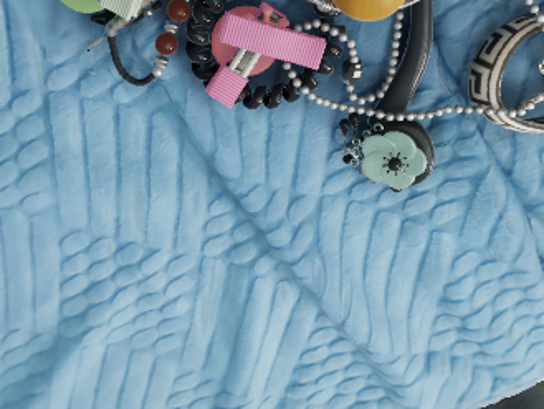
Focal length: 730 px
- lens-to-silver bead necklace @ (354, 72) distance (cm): 25
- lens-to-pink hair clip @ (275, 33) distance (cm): 23
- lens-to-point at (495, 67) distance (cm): 25
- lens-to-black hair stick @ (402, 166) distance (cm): 27
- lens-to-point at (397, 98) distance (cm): 26
